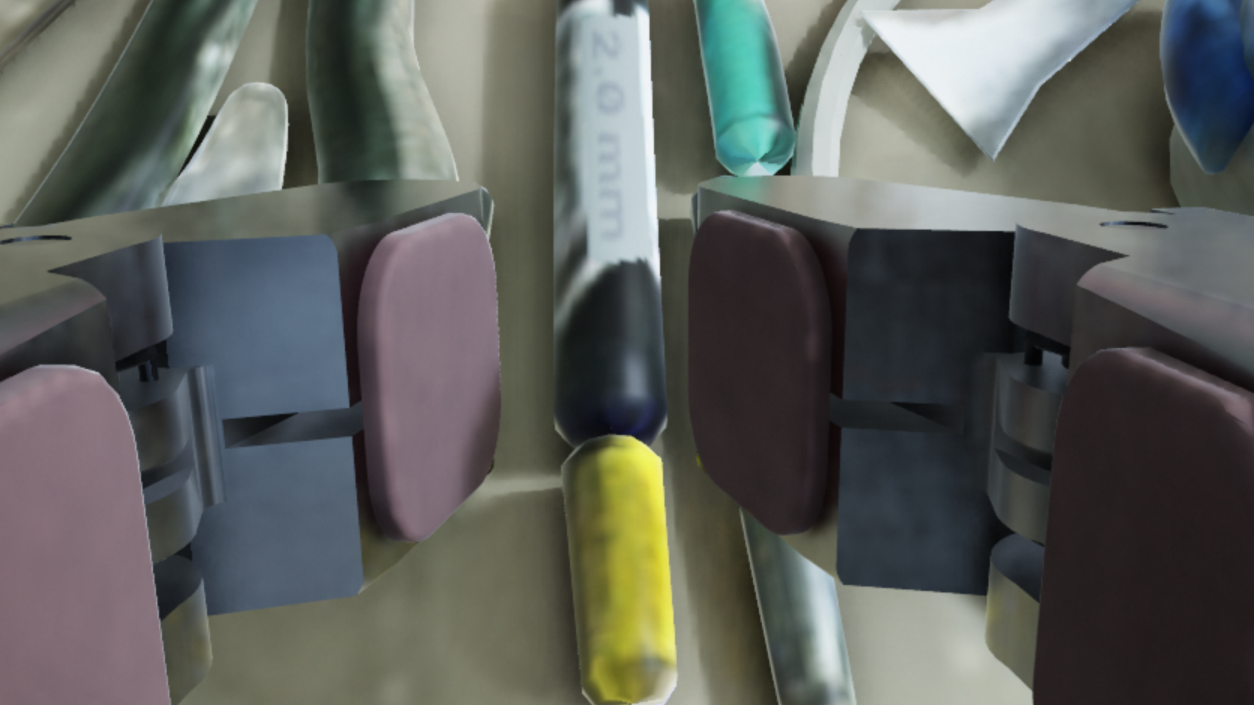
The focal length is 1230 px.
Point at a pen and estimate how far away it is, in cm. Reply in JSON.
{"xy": [744, 95], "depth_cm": 20.9}
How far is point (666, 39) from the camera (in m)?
0.234
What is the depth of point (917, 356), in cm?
10.7
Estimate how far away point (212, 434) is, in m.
0.104
